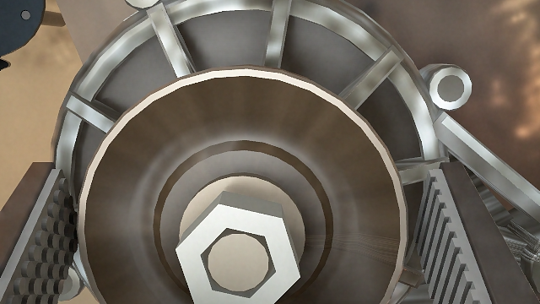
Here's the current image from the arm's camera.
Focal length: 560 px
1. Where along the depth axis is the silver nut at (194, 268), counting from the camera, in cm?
The distance from the camera to the silver nut at (194, 268) is 11.0 centimetres.
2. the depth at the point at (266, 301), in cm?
The point at (266, 301) appears at a camera distance of 11.1 centimetres.
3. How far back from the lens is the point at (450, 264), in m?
In camera coordinates, the point at (450, 264) has a depth of 0.111 metres.
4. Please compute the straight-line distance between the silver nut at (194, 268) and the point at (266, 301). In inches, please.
Going straight from the silver nut at (194, 268) to the point at (266, 301) covers 0.6 inches.
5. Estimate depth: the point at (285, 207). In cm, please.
In this image, the depth of the point at (285, 207) is roughly 12.4 centimetres.
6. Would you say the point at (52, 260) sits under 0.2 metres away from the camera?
Yep
